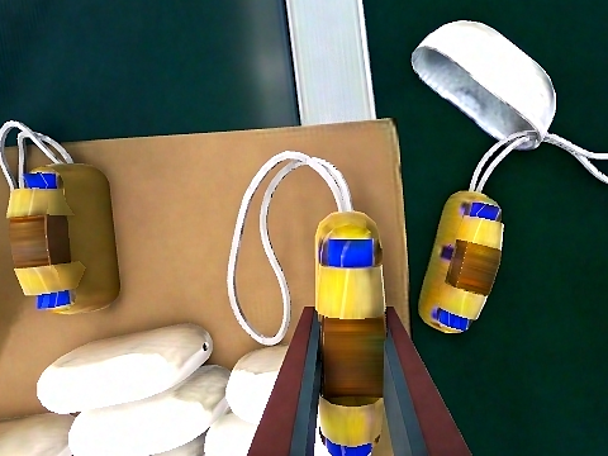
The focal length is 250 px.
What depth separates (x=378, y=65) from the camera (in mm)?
171

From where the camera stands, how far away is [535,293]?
0.518ft

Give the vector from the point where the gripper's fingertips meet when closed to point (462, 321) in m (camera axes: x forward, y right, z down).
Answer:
(0.039, 0.076, 0.013)

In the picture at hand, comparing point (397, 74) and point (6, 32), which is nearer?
point (397, 74)

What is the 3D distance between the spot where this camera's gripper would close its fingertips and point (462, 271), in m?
0.081

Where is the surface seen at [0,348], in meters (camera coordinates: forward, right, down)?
(0.211, -0.204, 0.083)

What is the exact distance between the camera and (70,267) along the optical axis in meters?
0.167

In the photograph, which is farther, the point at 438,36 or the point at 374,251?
the point at 438,36

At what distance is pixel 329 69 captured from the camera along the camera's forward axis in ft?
0.560

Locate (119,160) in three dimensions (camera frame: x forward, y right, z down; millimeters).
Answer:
(193, -120, -46)

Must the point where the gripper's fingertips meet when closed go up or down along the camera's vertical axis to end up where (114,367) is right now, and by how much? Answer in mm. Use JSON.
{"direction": "down", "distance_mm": 35}

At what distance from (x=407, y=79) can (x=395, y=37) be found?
3.0 centimetres

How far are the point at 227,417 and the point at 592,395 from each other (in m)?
0.253

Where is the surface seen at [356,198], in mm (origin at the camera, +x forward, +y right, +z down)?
(167, 38, -20)

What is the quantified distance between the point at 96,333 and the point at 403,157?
24.5 centimetres

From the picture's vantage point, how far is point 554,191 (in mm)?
154

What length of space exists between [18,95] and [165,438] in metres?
0.243

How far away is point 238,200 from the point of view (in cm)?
18.0

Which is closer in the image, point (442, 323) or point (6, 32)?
point (442, 323)

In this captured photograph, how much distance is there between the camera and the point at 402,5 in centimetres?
16.7

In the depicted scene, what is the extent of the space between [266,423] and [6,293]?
0.805 feet

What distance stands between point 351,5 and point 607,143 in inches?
7.92

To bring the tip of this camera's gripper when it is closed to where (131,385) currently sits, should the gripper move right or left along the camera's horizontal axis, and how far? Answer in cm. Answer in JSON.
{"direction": "left", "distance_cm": 11.0}

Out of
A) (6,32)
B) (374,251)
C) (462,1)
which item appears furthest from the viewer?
(6,32)

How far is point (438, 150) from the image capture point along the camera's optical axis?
166mm

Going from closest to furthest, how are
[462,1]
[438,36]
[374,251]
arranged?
[374,251] → [438,36] → [462,1]

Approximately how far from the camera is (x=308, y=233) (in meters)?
0.173
